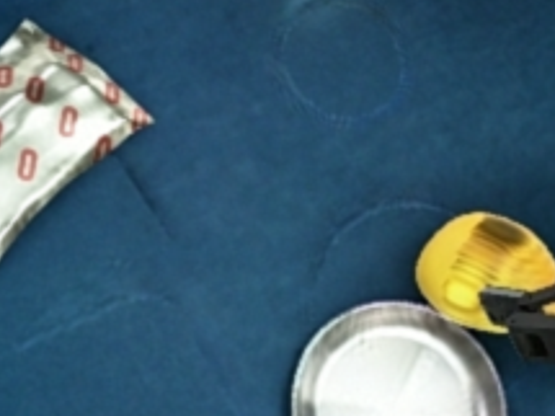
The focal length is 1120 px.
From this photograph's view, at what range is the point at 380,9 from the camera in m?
0.819

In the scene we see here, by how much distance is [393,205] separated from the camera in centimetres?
76.1

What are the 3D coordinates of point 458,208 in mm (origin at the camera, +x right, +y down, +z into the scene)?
(125, 0, 771)

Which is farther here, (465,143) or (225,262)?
(465,143)

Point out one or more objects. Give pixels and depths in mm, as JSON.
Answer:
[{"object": "foil snack packet", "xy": [34, 140], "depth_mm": 706}]

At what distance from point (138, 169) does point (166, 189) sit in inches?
0.87

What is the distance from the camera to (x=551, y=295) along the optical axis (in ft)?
1.934

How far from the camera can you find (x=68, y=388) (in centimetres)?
66.8

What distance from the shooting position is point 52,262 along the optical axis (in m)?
0.695

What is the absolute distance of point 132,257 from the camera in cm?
70.7

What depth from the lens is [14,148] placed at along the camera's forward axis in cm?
70.0

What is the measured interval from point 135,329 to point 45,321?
2.08 inches

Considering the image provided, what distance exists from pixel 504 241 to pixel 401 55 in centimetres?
18.6

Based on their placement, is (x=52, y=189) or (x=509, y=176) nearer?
(x=52, y=189)

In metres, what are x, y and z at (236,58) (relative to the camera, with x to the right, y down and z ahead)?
(-0.028, -0.102, 0.777)

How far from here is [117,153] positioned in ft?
2.398

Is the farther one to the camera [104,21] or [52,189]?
[104,21]

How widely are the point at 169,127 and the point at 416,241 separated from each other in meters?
0.181
